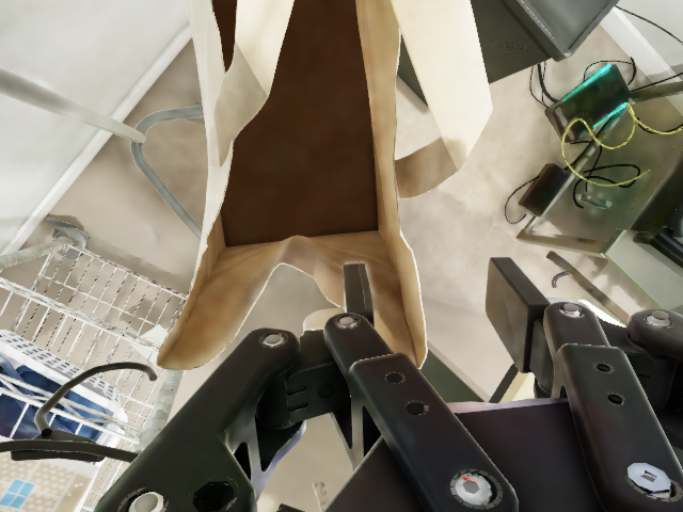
Input: Does the wire rack at (64,241) appear closer to the camera than the black clothes hanger at (56,440) in this picture?
A: No B: Yes
Output: A: No
Input: Does the pole stand at (28,90) appear closer to the camera than point (376,36) in this picture?
A: Yes B: No
Output: B: No
Input: Does point (540,170) appear closer to the camera than point (220,318) in this picture?
A: No B: Yes
Output: A: No
Input: Does point (200,232) appear closer to the camera than point (462,27) in this picture?
A: No B: Yes
Output: A: No
Input: Does point (22,201) appear closer to the camera than point (638,52) in this picture?
A: Yes B: No
Output: A: Yes
